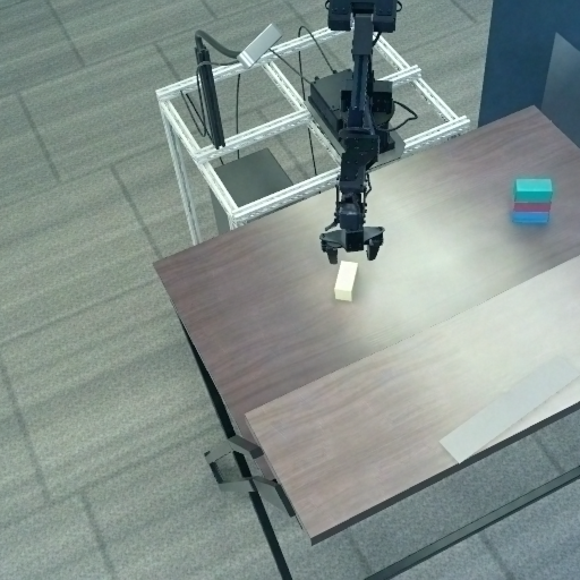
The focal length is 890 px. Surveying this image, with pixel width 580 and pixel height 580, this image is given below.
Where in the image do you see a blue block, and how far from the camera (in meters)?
(540,215), 1.523 meters

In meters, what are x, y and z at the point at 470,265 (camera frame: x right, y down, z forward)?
(0.303, -0.041, 1.492)

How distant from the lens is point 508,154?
164.3 centimetres

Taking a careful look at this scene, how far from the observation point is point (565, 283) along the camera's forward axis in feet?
4.25

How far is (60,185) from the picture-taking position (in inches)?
106.69

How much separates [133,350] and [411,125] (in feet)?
3.68

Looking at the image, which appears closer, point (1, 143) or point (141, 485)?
point (141, 485)

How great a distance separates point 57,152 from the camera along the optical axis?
9.190 feet

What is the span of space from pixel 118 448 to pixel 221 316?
0.82 metres

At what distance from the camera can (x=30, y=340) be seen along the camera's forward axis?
236.1cm

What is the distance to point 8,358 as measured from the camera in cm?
233.0

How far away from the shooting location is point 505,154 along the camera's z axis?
164.4 centimetres

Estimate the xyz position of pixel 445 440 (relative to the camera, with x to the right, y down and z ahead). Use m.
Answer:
(0.203, 0.195, 1.155)

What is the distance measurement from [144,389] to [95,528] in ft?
1.22

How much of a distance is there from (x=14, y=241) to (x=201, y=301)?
4.213 ft

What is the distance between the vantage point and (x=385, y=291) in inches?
57.94

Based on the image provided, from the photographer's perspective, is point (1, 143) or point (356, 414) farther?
point (1, 143)

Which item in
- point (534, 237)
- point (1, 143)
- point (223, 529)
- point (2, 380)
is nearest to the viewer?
point (534, 237)
